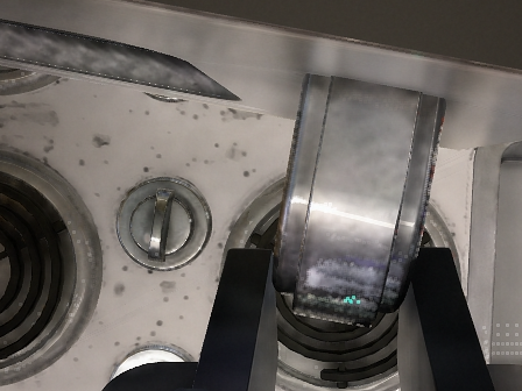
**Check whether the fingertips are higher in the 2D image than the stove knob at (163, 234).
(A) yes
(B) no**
B

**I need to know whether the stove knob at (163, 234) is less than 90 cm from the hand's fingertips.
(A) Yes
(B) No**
A

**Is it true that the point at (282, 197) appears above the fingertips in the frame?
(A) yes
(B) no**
A

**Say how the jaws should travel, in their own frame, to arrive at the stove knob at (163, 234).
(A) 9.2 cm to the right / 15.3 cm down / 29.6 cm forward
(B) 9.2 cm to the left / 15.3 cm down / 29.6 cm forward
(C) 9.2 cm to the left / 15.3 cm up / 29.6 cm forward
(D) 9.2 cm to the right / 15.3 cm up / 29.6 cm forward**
B

